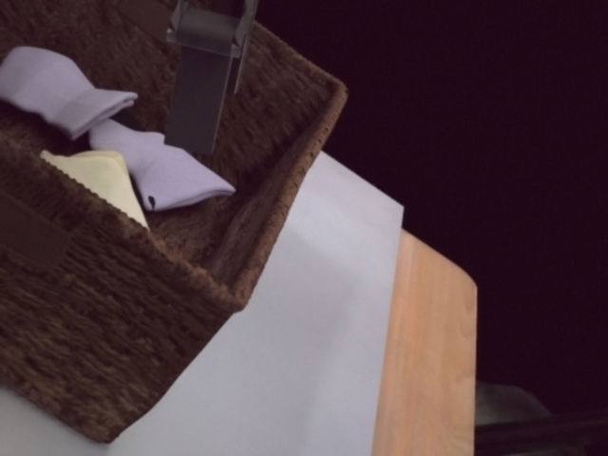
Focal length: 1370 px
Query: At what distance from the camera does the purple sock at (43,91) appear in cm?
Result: 94.2
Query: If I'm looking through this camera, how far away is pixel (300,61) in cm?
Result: 101.1
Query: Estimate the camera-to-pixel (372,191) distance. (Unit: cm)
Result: 124.3
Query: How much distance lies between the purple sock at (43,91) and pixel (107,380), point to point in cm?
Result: 30.2
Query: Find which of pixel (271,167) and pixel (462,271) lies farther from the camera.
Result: pixel (462,271)
